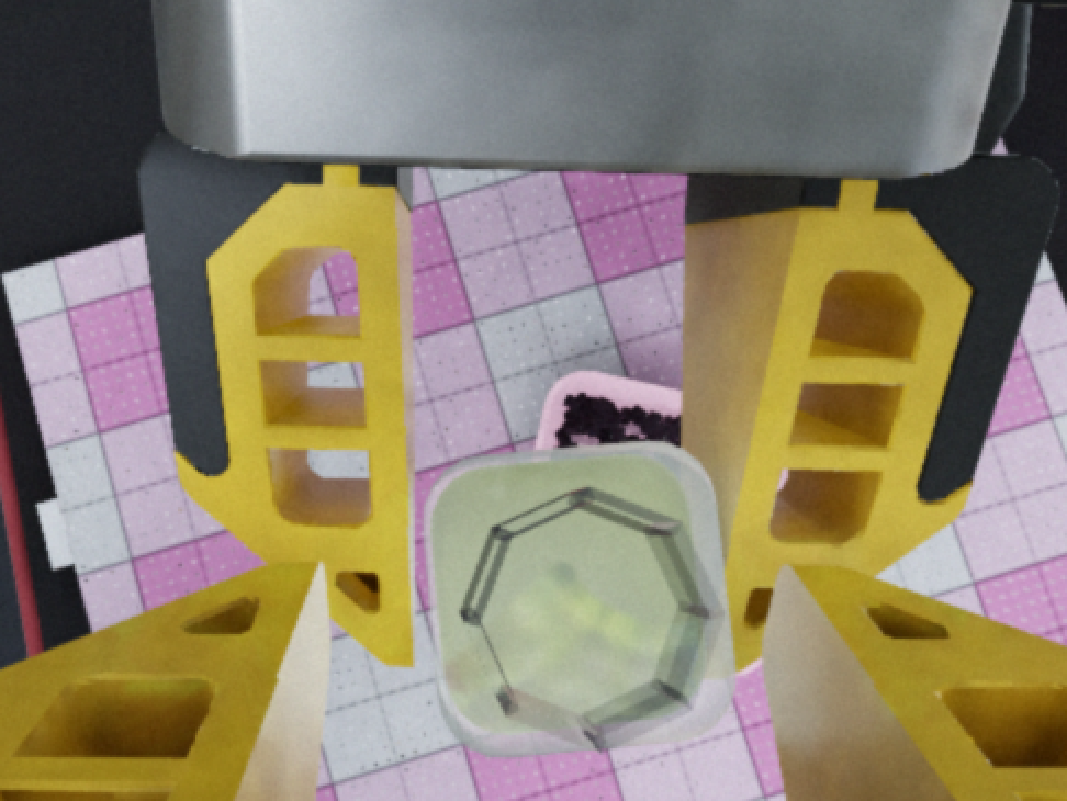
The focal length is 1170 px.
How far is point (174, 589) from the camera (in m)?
0.24
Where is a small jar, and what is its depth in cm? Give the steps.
Pixel: (560, 558)
Opposite edges: (430, 614), (726, 588)
Apparent size = √((726 - 430)² + (614 - 588)²) = 297 px
Actual size ≈ 3.2 cm
Distance from the camera = focal length × actual size / apparent size = 1170 × 3.2 / 297 = 12.6 cm
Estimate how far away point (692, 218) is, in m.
0.17
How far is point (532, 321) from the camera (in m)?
0.24
